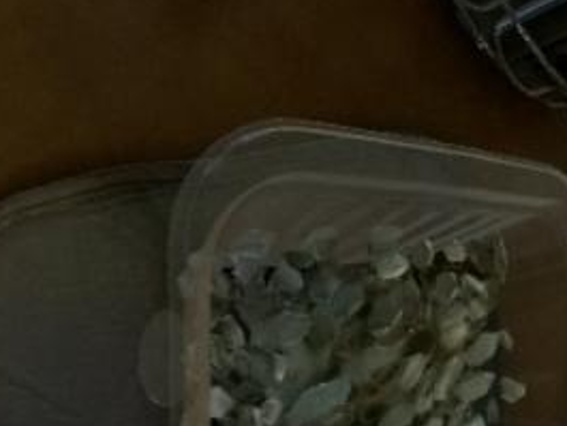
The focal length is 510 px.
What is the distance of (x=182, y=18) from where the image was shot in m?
0.176

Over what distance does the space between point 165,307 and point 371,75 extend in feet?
0.431

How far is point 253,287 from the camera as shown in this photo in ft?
0.475

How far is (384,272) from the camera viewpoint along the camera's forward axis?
144 mm

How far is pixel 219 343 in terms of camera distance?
12.1cm

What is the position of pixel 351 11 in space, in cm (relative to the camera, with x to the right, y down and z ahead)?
(3.3, -8.9, 21.4)

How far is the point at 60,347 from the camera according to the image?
0.421 ft

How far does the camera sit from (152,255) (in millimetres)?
146

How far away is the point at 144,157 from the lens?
161 mm

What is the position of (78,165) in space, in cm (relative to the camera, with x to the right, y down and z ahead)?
(-6.5, -1.5, 15.1)

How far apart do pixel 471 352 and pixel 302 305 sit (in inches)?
2.34

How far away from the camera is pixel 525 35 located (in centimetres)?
19.3

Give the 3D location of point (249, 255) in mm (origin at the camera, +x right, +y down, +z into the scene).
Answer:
(-9, 11, 134)

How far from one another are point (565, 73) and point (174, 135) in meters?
0.178

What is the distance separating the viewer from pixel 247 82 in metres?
0.183
